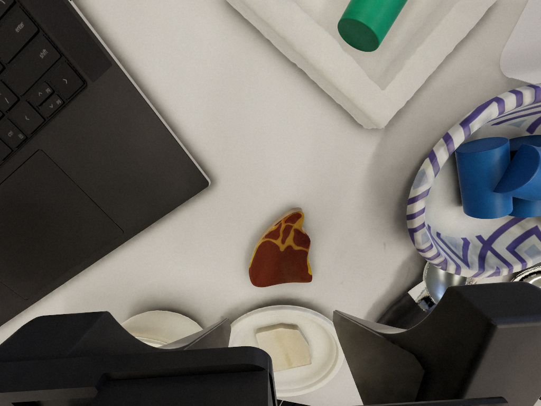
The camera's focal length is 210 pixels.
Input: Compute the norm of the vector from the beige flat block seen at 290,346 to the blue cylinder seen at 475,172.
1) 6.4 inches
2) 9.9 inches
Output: 2)
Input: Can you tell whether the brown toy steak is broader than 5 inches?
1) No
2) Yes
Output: 1)
